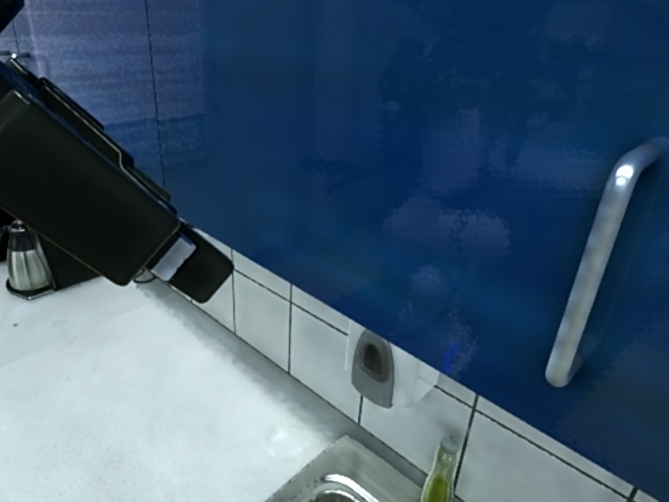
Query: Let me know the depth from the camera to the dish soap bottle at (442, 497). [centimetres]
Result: 80.7 cm.
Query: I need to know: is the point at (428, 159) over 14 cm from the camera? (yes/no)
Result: Yes.
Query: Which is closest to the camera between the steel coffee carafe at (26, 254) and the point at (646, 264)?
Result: The point at (646, 264).
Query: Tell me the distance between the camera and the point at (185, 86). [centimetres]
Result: 39.2 cm.
